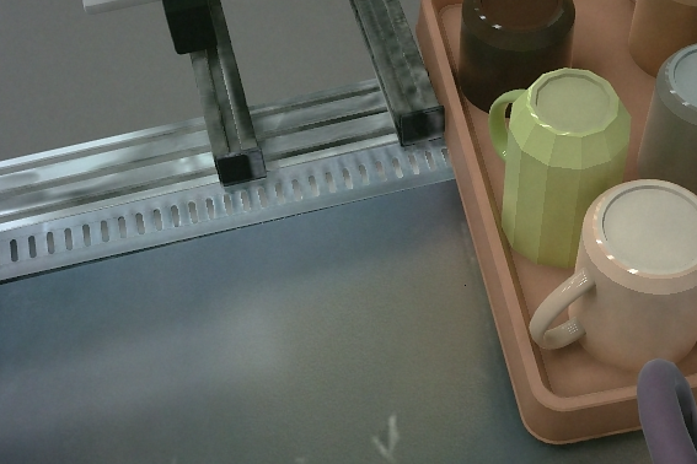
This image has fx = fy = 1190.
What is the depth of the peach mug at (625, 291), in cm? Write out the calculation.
Real size: about 11.1 cm
Edges: (604, 363), (659, 180)
Apparent size = sqrt((659 - 604)^2 + (363 - 180)^2) = 191 px
Depth = focal length * real size / apparent size = 1190 * 11.1 / 191 = 69.2 cm
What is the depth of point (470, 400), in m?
0.694
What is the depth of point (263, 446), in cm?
67.9
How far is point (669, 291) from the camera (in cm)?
61.6
